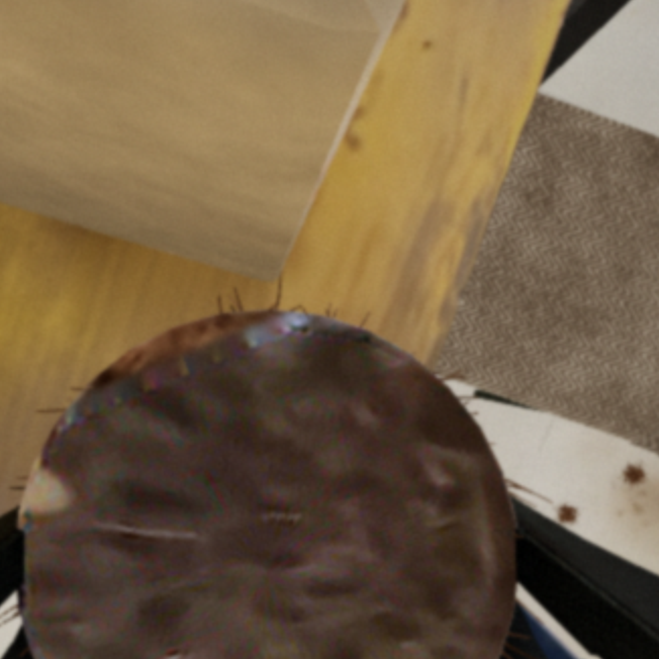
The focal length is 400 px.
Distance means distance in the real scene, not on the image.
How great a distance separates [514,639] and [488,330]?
1.860ft

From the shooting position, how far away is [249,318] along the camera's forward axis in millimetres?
65

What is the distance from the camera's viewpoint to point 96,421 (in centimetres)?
5.8

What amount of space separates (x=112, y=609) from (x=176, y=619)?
0.011m

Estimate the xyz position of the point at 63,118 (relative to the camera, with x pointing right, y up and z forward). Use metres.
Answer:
(-0.062, 0.045, 0.086)

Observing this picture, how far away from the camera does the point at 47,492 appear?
56 mm

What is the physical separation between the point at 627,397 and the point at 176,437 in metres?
0.734

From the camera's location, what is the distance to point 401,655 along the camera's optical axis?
2.47 inches

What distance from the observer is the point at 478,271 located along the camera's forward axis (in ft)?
2.030

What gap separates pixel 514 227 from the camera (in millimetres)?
631

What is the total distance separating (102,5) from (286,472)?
0.234 feet

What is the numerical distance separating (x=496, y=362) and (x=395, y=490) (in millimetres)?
590

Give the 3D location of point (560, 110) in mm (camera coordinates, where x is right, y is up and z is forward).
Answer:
(296, 285, 652)

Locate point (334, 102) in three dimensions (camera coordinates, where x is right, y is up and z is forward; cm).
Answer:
(-0.1, 3.3, 6.6)

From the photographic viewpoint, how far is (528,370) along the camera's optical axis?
62.4 centimetres

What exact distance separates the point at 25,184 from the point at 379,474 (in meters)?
0.169

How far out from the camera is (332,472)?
0.063 meters

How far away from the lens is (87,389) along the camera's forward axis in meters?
0.058
